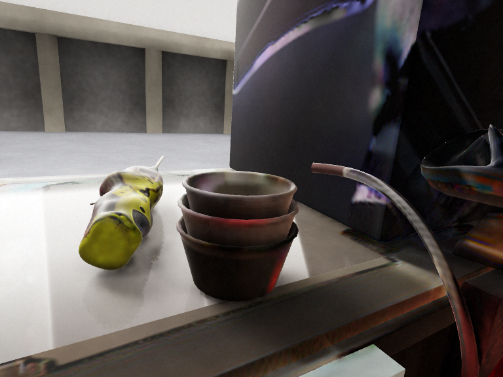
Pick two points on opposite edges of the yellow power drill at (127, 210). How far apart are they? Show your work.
True size ≈ 5.3 cm
Edge pixels: (97, 200), (153, 219)
Size in the image = √((153 - 97)² + (219 - 200)²) = 59 px
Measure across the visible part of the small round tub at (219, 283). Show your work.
True size ≈ 6.8 cm
Edge pixels: (186, 257), (284, 262)
Size in the image = √((284 - 186)² + (262 - 257)²) = 98 px
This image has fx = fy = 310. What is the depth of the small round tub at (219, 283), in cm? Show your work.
Distance from the camera = focal length × true size / size in the image = 310 × 6.8 / 98 = 21.5 cm
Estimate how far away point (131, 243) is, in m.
0.237
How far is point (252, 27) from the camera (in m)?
0.550
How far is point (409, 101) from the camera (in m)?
0.300
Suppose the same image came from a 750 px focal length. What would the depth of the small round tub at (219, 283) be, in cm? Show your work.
Distance from the camera = focal length × true size / size in the image = 750 × 6.8 / 98 = 52.0 cm
